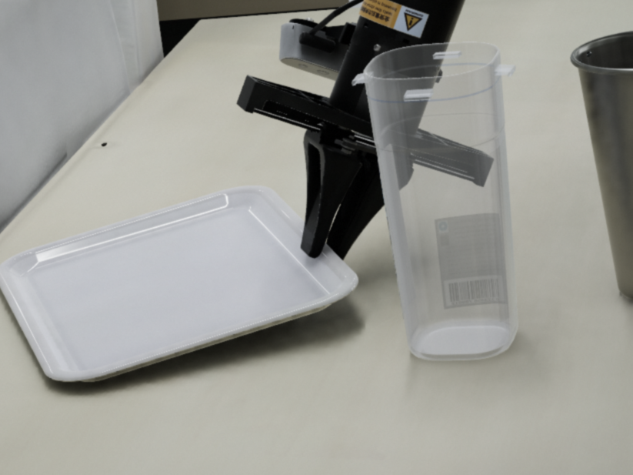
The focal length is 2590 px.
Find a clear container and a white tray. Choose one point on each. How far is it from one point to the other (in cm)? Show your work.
Clear container: at (452, 159), depth ≈ 142.3 cm
White tray: at (151, 296), depth ≈ 161.8 cm
Difference in the image plane ≈ 19.1 cm
Depth difference = 161.8 − 142.3 = 19.5 cm
Straight-line distance = √(difference in the image plane² + depth difference²) = √(19.1² + 19.5²) = 27.3 cm
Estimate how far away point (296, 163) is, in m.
1.886
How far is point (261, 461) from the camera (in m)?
1.367
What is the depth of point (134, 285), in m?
1.644
